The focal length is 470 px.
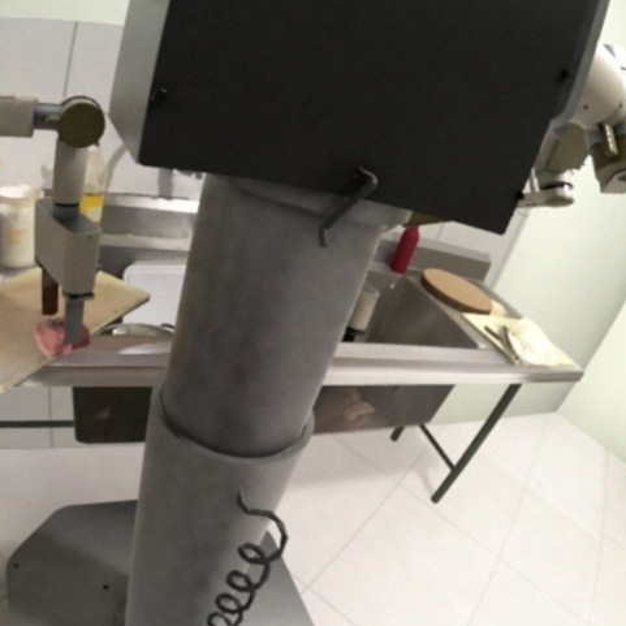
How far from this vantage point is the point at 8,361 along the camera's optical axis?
1.827 ft

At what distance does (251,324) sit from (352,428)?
2.876ft

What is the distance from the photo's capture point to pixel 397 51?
22.4 cm

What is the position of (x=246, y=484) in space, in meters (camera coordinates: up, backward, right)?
(-0.146, -0.379, -0.055)

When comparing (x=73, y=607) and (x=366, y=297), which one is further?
(x=366, y=297)

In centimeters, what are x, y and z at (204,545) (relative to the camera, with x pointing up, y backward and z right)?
(-23.1, -41.7, -10.3)

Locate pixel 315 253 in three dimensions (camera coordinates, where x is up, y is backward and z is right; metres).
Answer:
(0.037, -0.294, 0.002)

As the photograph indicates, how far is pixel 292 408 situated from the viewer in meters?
0.365

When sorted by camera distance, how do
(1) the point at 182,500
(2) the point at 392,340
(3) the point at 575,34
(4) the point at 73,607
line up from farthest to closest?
(2) the point at 392,340 → (4) the point at 73,607 → (1) the point at 182,500 → (3) the point at 575,34

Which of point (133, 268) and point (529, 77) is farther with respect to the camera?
point (133, 268)

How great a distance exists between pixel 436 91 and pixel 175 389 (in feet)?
0.963

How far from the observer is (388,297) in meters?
1.471

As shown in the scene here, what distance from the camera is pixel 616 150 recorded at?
1.374ft

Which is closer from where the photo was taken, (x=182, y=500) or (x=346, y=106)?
(x=346, y=106)

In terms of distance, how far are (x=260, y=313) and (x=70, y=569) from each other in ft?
2.456

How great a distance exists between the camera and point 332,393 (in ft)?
3.344

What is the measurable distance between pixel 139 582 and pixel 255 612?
38.0cm

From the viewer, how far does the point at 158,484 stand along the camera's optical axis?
401 millimetres

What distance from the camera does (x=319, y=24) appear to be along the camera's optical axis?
19.9 cm

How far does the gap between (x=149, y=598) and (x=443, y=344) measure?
101.1cm

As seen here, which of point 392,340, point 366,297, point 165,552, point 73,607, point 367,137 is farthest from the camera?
point 392,340

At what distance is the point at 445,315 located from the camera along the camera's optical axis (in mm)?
1286

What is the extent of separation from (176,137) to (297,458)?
0.301 meters
